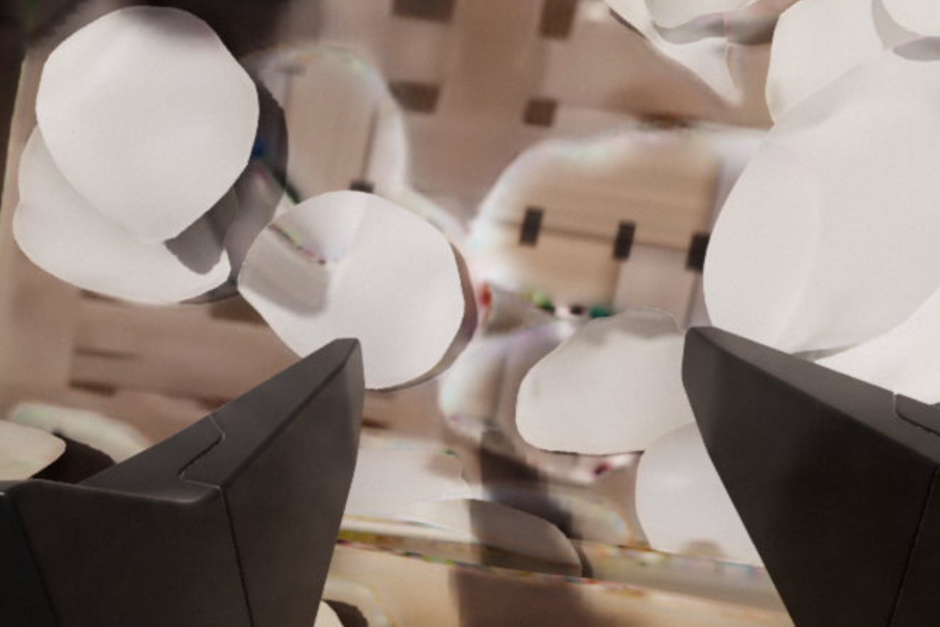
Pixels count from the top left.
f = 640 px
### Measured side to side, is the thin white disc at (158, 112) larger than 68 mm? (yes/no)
no

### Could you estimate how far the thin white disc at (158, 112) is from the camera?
131 mm

